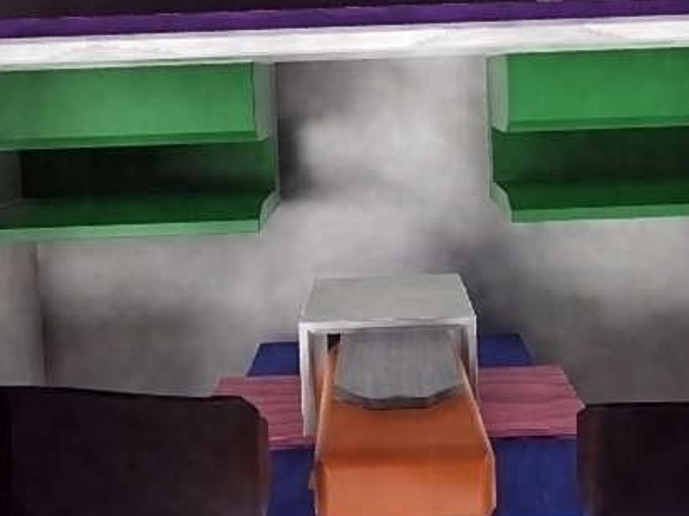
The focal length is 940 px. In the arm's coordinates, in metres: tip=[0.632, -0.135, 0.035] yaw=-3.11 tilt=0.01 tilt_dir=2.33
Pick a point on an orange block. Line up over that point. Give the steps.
Orange block: at (411, 402)
Spot straight below the gripper: (413, 339)
Error right in the picture ≈ -0.002 m
Error up in the picture ≈ 0.001 m
Picture right, in the arm's axes = (cos(yaw), sin(yaw)) = (cos(-3.11), sin(-3.11)) = (-1.000, -0.032)
Picture up, in the arm's axes = (-sin(yaw), cos(yaw)) = (0.032, -1.000)
Move = error right × picture right + error up × picture up = -0.002 × (-1.000, -0.032) + 0.001 × (0.032, -1.000) = (0.002, -0.001) m
Target = tip + move = (0.632, -0.135) + (0.002, -0.001) = (0.634, -0.136) m
Distance to move = √(0.002² + (-0.001)²) = 0.002 m
Lined up before moving (within 0.02 m)? 0.002 < 0.02, so yes
